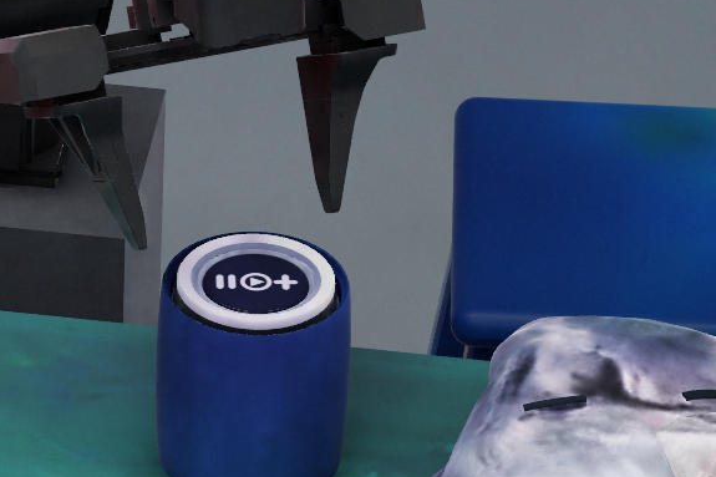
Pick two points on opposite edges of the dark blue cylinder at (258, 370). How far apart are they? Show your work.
Actual size ≈ 8.7 cm
Edge pixels: (155, 366), (349, 374)
Apparent size = √((349 - 155)² + (374 - 366)²) = 194 px
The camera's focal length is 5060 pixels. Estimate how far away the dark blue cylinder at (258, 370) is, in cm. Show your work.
Distance = focal length · actual size / apparent size = 5060 · 8.7 / 194 = 226.9 cm
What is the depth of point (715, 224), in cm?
293.1
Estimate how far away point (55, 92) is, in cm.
216.5
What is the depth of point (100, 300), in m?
2.490
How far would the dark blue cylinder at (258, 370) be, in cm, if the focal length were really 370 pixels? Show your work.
Distance = focal length · actual size / apparent size = 370 · 8.7 / 194 = 16.6 cm
